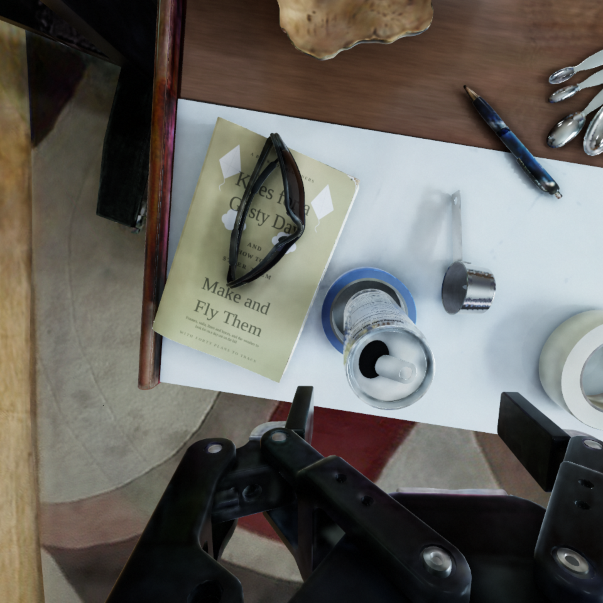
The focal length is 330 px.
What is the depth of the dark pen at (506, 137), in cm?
31.2
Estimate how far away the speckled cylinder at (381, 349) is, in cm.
19.9
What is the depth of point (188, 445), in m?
0.823
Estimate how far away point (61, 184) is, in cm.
71.9
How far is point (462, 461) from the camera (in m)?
0.824
